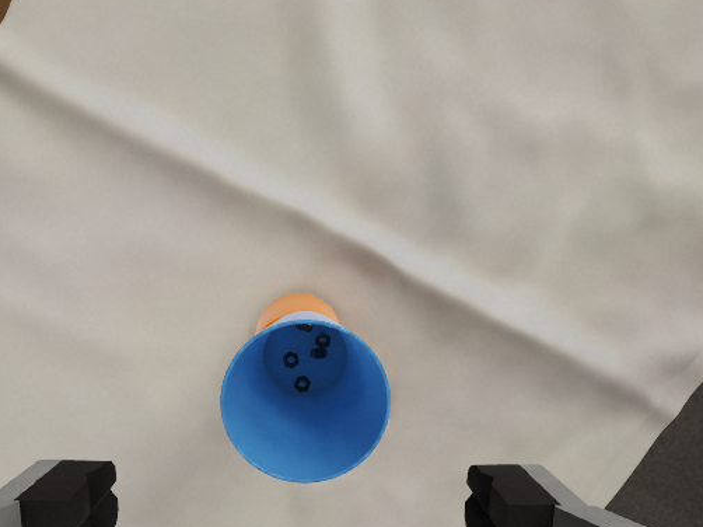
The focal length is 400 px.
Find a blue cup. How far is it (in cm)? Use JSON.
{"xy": [318, 419], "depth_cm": 19.6}
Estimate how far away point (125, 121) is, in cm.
27.6
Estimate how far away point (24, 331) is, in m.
0.303
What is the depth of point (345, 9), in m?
0.267
